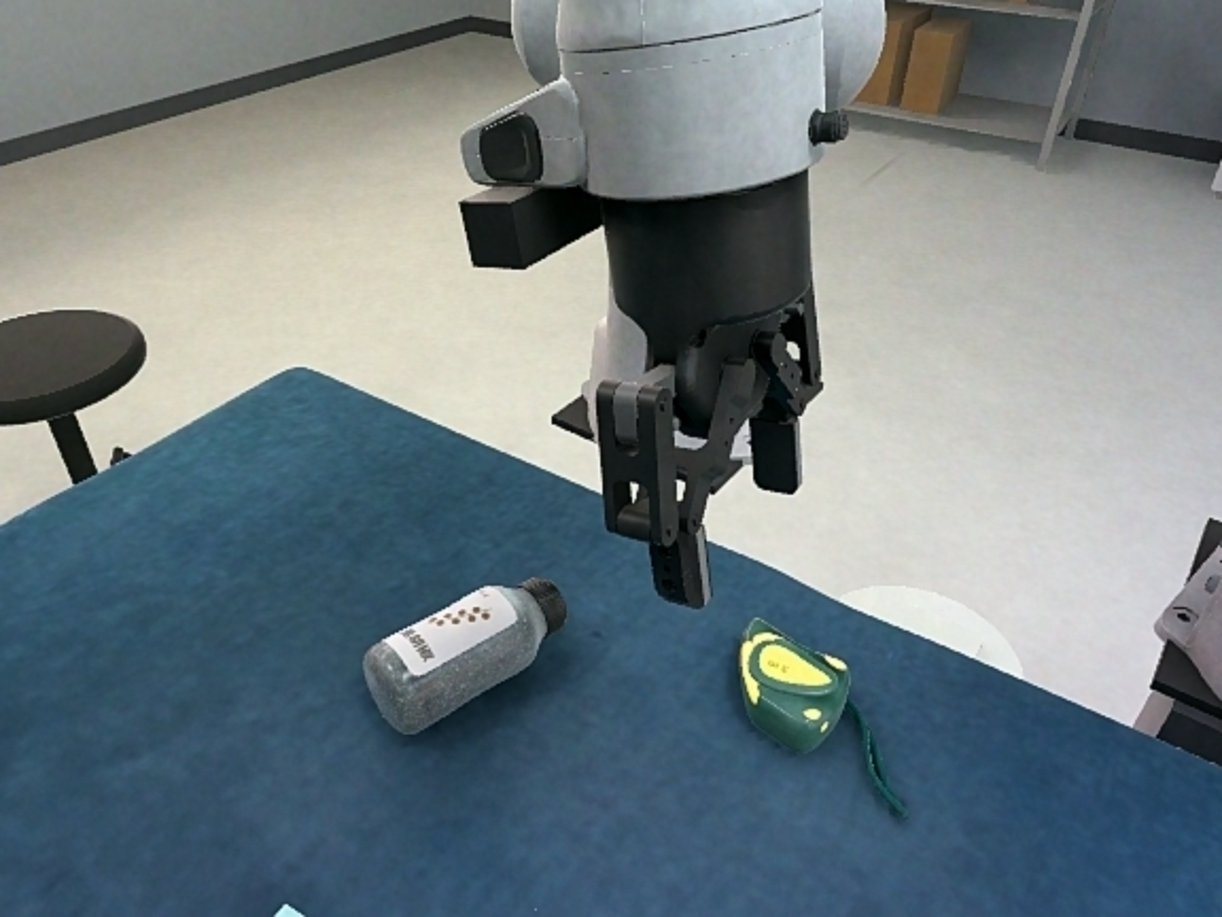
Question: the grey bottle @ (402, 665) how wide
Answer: Around 5.6cm across.

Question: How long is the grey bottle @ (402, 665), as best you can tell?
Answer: Somewhere around 11.4cm.

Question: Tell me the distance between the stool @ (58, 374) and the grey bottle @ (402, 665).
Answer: Somewhere around 116.3cm.

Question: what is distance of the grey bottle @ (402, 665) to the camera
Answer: That's 54.6cm.

